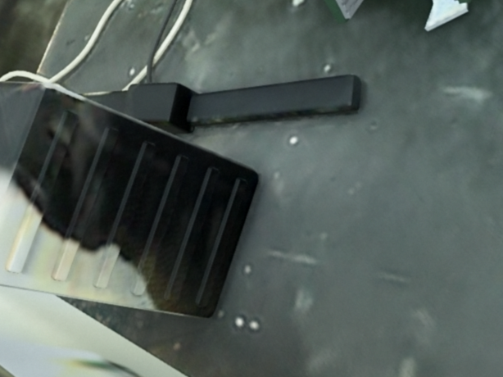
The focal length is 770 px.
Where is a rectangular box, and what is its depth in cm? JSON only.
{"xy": [156, 213], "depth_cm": 41.6}
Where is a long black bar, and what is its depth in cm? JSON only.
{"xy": [164, 105], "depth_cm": 51.8}
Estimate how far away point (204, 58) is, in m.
0.553
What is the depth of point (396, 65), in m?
0.451
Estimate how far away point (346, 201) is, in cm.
43.9
